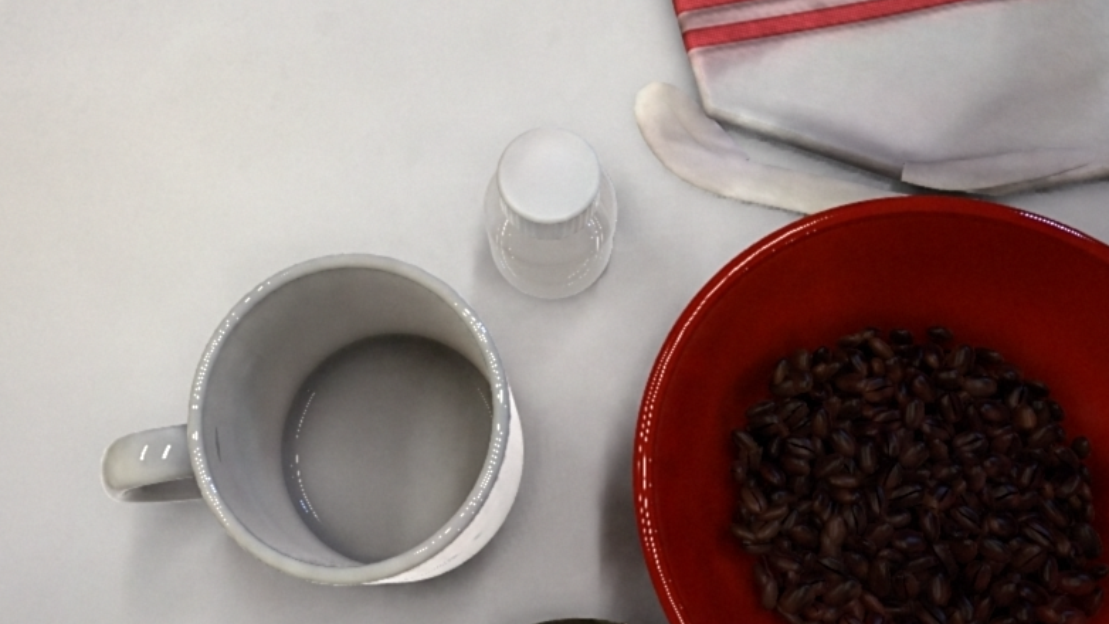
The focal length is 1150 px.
**How wide do my fingers need to spread to hold the mug? Tell me briefly.**
I'd estimate 9.7 cm.

**Give the depth of the mug relative to the camera. Tell me briefly.**
Close to 36.9 cm.

**The beans seen at (911, 499) — depth? Tell me briefly.**
I'd estimate 32.9 cm.

**If I drew a straight line from the mug seen at (411, 443) to the beans seen at (911, 499), how long would it be? Tell me briefly.**
14.8 cm or so.

